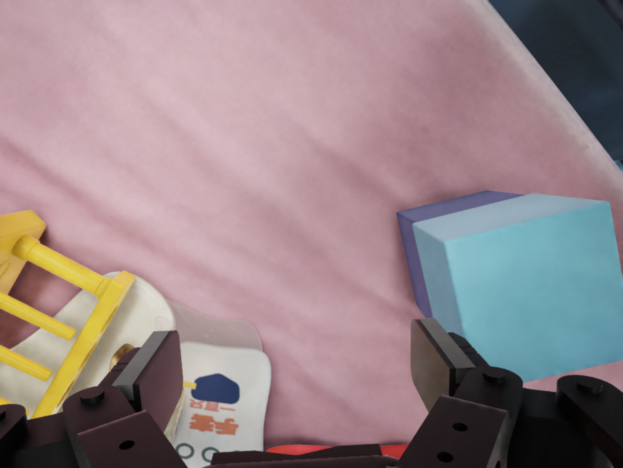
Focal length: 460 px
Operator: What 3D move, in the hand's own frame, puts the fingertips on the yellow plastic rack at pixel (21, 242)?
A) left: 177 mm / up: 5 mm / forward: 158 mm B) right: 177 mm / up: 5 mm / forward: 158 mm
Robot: A) left: 177 mm / up: 5 mm / forward: 158 mm
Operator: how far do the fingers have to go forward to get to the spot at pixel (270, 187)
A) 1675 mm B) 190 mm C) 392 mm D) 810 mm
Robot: B) 190 mm
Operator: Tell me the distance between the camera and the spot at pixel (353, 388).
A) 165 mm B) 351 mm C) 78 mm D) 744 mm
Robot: B) 351 mm
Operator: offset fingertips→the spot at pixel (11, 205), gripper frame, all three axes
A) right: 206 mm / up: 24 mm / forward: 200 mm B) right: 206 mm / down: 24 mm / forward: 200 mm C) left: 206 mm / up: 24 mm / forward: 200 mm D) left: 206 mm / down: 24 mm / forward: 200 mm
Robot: C) left: 206 mm / up: 24 mm / forward: 200 mm
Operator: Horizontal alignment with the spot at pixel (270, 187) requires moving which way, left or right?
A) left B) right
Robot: A) left
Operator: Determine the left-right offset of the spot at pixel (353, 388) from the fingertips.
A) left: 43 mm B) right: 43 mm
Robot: B) right: 43 mm
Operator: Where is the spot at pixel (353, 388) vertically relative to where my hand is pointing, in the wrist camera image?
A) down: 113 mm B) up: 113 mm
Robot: A) down: 113 mm
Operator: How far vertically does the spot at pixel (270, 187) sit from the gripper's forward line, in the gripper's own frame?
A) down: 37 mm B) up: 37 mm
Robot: B) up: 37 mm
